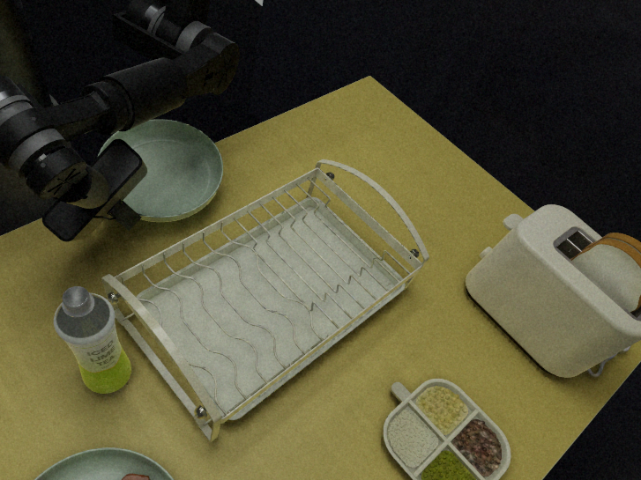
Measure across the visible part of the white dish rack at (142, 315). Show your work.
Actual span ≈ 24.6 cm
Edge pixels: (223, 217), (322, 346)
Span in pixels = sqrt((322 - 223)^2 + (346 - 217)^2) = 163 px
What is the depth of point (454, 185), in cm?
92.9
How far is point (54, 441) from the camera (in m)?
0.58
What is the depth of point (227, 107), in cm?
206.0
